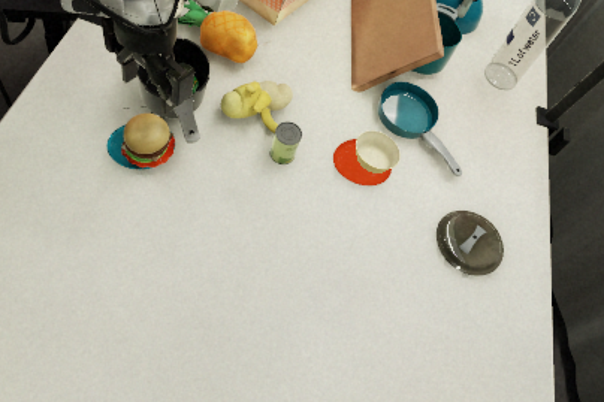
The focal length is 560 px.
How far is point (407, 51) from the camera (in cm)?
101.9
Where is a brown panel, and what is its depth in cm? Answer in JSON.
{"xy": [381, 32], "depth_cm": 108.8}
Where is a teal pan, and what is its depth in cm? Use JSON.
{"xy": [399, 106], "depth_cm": 106.1}
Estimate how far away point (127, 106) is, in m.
0.93
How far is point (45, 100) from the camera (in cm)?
90.5
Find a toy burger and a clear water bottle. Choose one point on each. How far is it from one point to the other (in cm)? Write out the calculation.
Toy burger: pixel (142, 141), depth ≈ 82.9 cm
Clear water bottle: pixel (524, 48), depth ≈ 105.2 cm
Difference across the image ≈ 66.5 cm
Depth difference = 105.2 - 82.9 = 22.3 cm
Total distance = √(difference across the image² + depth difference²) = √(66.5² + 22.3²) = 70.1 cm
